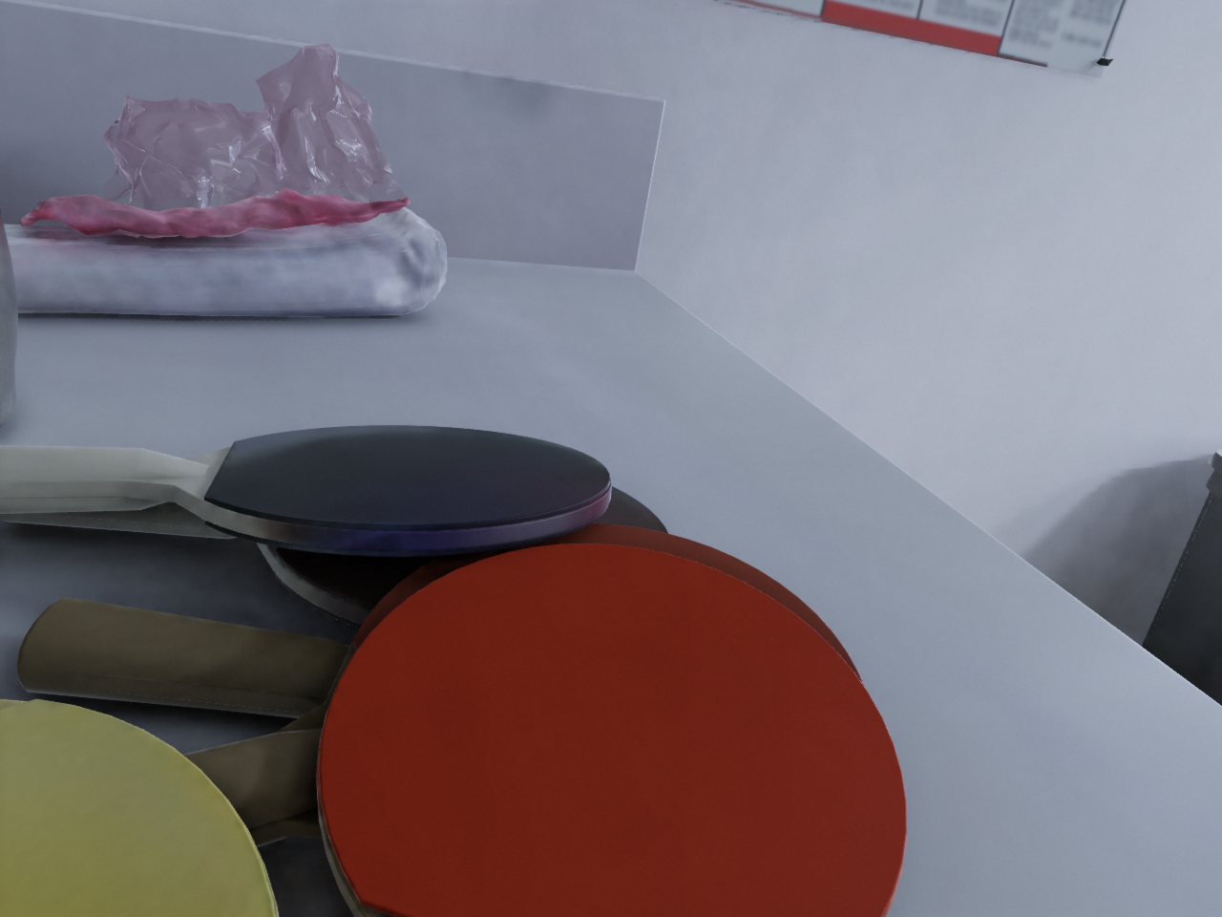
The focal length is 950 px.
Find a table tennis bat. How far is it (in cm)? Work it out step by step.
Pixel: (101, 648)
Endpoints: (179, 705), (188, 616)
Apparent size = √((188 − 179)² + (705 − 616)²) = 89 px
Actual size ≈ 2.7 cm
Depth = focal length × actual size ÷ apparent size = 950 × 2.7 ÷ 89 = 28.8 cm
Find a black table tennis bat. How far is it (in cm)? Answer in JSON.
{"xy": [399, 465], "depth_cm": 35.6}
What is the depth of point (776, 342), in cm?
100.9
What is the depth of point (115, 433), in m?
0.433
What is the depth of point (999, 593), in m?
0.432
